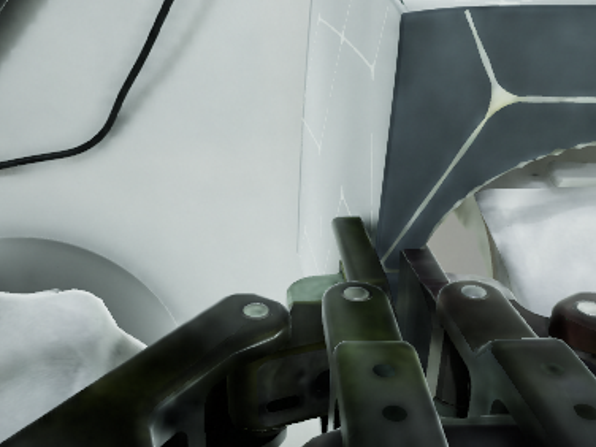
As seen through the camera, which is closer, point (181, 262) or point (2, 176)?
point (2, 176)

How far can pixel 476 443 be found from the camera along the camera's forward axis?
9.3 centimetres

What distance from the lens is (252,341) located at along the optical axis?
0.111 meters

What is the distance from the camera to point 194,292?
0.362 m

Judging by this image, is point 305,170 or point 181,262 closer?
point 305,170

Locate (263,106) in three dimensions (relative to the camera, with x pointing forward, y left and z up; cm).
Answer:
(32.7, 1.6, 5.5)

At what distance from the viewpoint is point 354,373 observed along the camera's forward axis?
95 millimetres

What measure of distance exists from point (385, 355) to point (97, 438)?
4.1 cm

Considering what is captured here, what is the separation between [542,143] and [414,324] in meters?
0.043

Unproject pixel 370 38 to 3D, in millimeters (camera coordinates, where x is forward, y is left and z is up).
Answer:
(162, -16, 42)

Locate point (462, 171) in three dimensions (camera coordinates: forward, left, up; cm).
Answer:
(14.2, -3.2, 1.0)

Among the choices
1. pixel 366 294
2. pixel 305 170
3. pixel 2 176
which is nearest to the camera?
pixel 366 294

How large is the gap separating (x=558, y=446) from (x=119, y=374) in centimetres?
5.9

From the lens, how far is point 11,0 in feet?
0.979

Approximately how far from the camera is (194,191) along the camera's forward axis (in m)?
0.340

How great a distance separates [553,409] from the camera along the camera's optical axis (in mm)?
89

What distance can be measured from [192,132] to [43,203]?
8.3 centimetres

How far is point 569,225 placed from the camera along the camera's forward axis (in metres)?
0.152

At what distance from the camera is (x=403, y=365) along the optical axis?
9.7 centimetres

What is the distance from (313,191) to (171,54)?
0.114 metres

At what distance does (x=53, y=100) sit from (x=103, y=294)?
0.310 feet

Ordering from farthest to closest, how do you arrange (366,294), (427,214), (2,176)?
(2,176) > (427,214) > (366,294)
